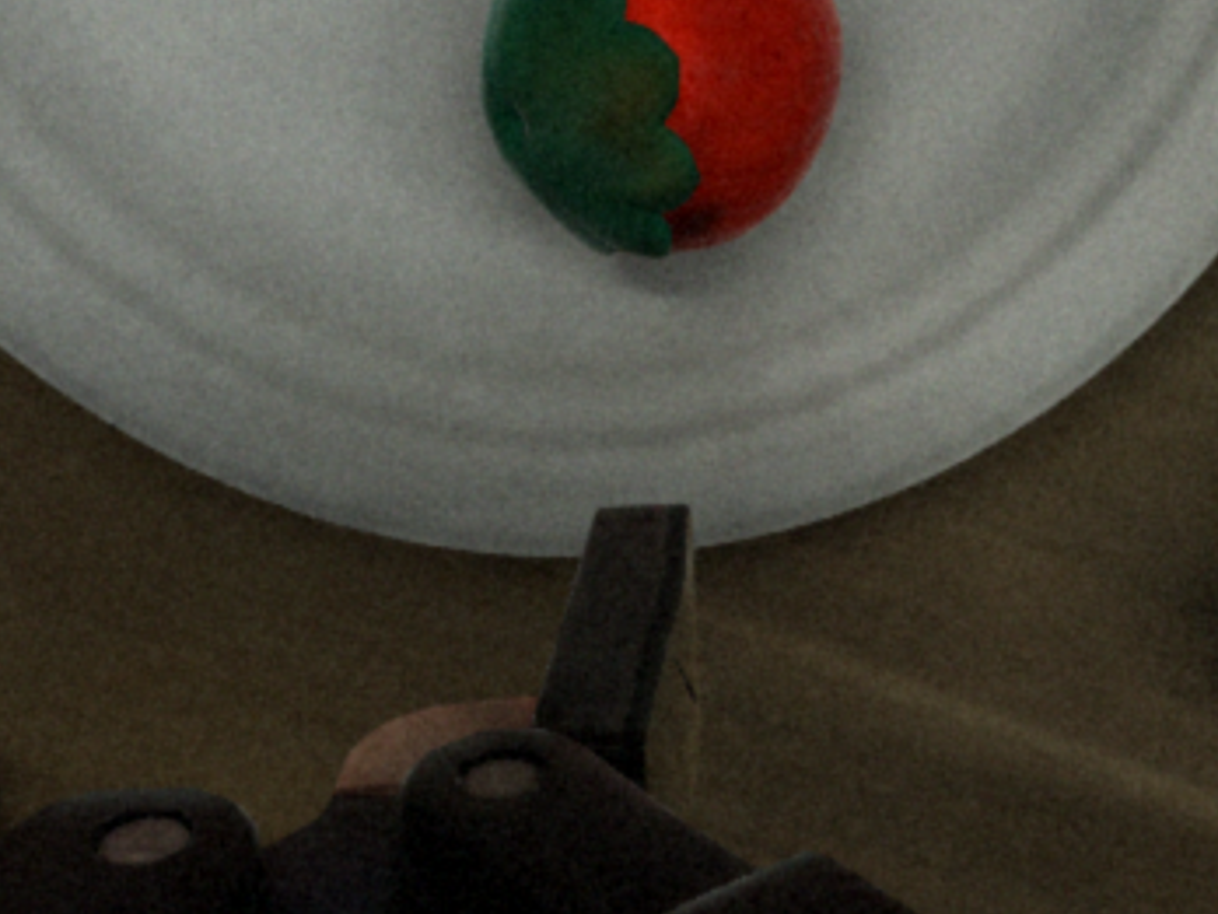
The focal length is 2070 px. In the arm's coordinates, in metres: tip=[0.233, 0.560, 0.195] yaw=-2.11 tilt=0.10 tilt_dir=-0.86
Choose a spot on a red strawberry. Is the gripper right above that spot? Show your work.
Red strawberry: at (596, 96)
Where the gripper would land: (1039, 263)
Gap right in the image ≈ -0.055 m
Gap up in the image ≈ 0.026 m
Image right, in the arm's axes = (cos(yaw), sin(yaw)) = (cos(-2.11), sin(-2.11)) = (-0.513, -0.858)
Image up, in the arm's axes = (-sin(yaw), cos(yaw)) = (0.858, -0.513)
Move = gap right × image right + gap up × image up = -0.055 × (-0.513, -0.858) + 0.026 × (0.858, -0.513) = (0.051, 0.034) m
Target = tip + move = (0.233, 0.560) + (0.051, 0.034) = (0.284, 0.594) m
Length of the move = √(0.051² + 0.034²) = 0.061 m
Lined up (within 0.02 m)? 0.061 ≥ 0.02, so no
